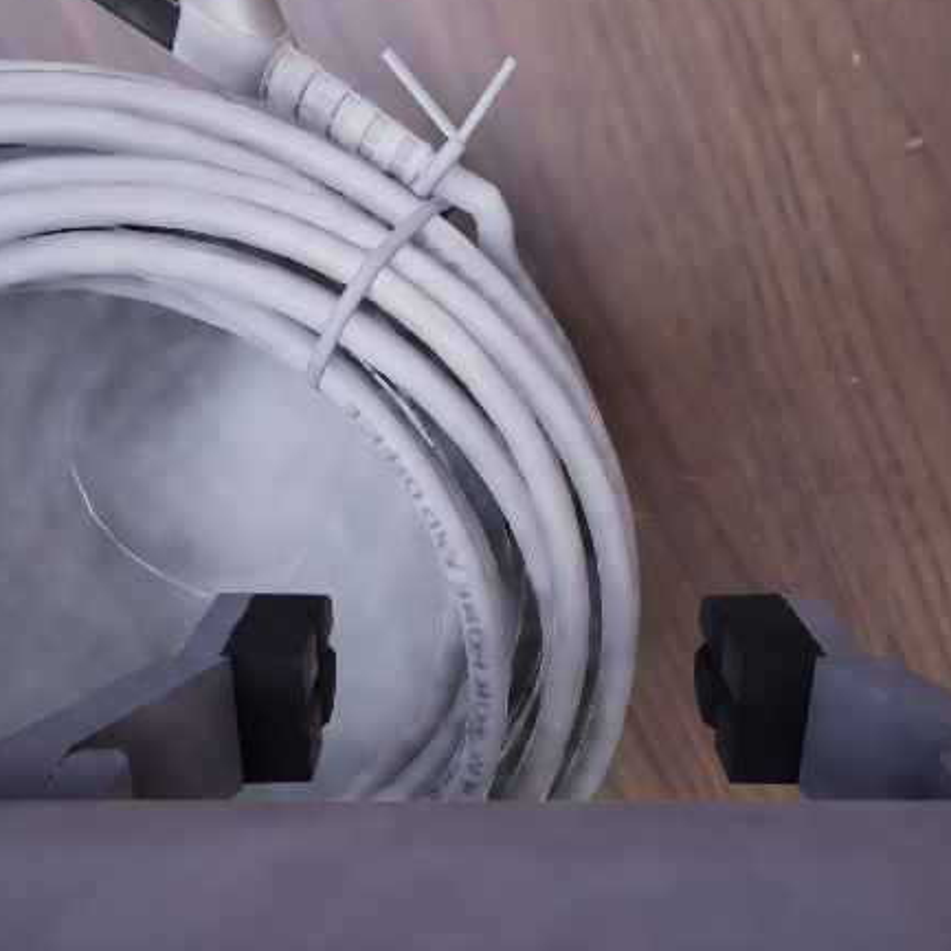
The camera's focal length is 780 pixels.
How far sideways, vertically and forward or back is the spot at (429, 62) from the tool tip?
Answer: 1.6 cm to the left / 8.5 cm up / 8.3 cm forward
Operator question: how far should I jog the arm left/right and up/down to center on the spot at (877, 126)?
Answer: 8.0 cm to the right / 7.3 cm up
